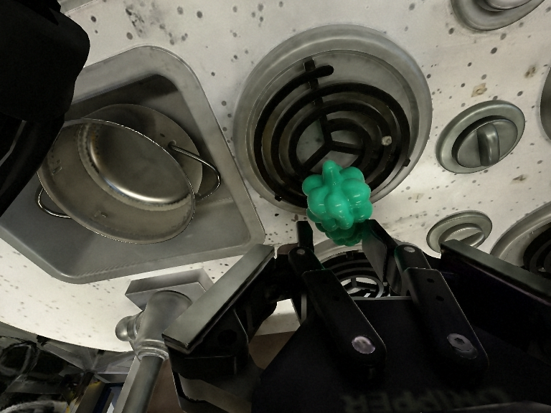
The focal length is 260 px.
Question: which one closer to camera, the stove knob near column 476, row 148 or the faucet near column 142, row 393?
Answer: The stove knob, by the look of it.

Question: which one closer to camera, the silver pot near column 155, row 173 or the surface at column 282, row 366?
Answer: The surface at column 282, row 366, by the look of it.

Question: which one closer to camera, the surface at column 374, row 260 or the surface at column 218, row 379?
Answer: The surface at column 218, row 379, by the look of it.

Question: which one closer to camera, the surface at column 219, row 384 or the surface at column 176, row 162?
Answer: The surface at column 219, row 384, by the look of it.

